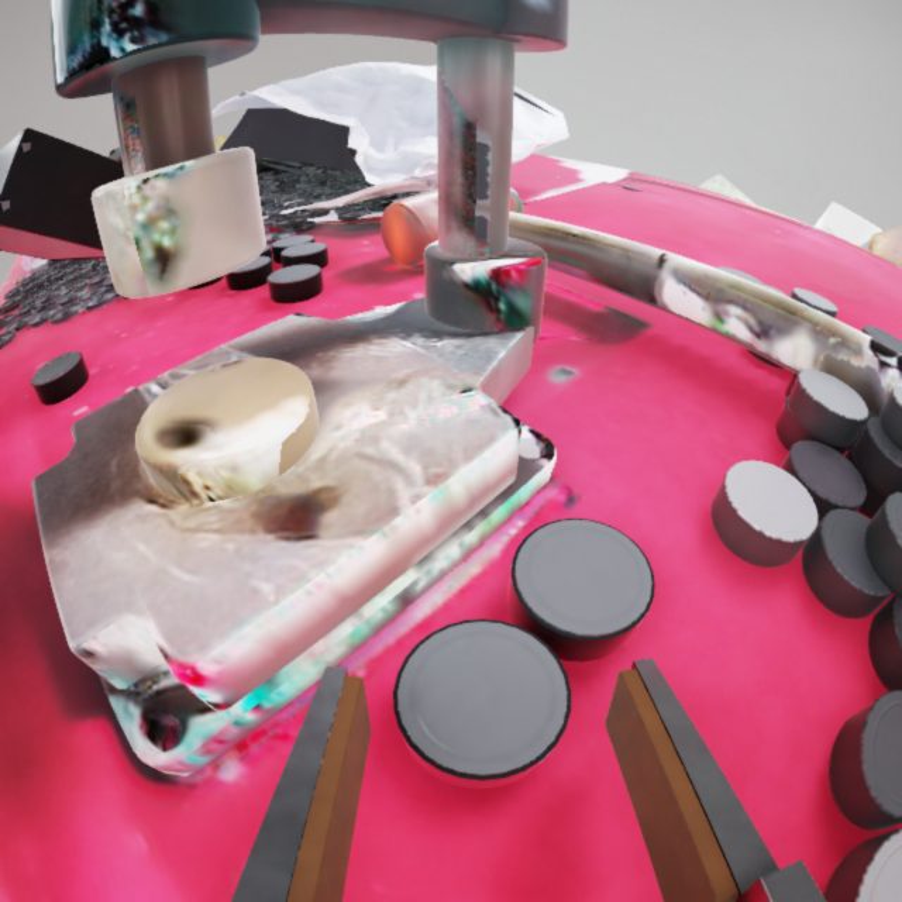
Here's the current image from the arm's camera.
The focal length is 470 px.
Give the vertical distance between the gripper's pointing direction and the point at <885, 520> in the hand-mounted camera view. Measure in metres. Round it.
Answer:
0.02 meters up
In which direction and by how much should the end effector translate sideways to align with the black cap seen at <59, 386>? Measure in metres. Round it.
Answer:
0.21 meters left
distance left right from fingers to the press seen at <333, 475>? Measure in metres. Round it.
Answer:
0.03 meters left
